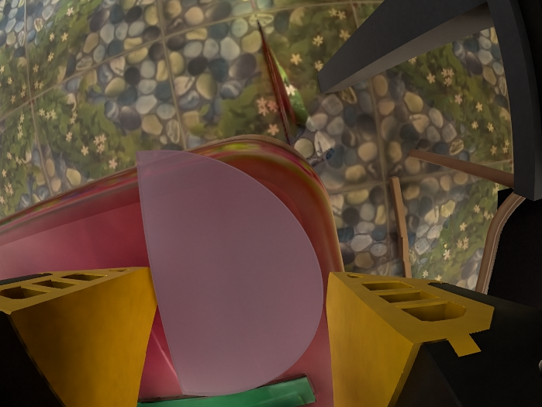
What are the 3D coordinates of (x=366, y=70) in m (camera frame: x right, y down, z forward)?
(0.107, -0.151, 0.291)

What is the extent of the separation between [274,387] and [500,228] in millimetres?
298

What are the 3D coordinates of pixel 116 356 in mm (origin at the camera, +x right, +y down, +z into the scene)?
(-40, 39, 60)

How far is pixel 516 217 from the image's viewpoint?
28.7cm

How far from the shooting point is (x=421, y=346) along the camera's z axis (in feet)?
0.09

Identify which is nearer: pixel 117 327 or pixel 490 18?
pixel 117 327

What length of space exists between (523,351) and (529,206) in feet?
1.36

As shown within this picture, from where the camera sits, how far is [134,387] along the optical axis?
6.5 cm

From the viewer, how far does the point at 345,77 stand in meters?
0.35

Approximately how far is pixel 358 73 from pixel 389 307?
1.076 feet

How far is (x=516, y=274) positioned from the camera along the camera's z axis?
310 mm

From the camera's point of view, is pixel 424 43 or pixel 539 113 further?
pixel 424 43

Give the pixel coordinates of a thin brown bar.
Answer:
(399, 215)

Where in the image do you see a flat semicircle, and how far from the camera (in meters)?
(201, 229), 0.083 meters

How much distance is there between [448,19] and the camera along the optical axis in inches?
4.55

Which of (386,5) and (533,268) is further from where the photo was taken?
(533,268)

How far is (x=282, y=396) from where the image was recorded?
0.11m

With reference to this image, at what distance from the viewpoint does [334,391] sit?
6.7 centimetres

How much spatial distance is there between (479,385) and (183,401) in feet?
0.45
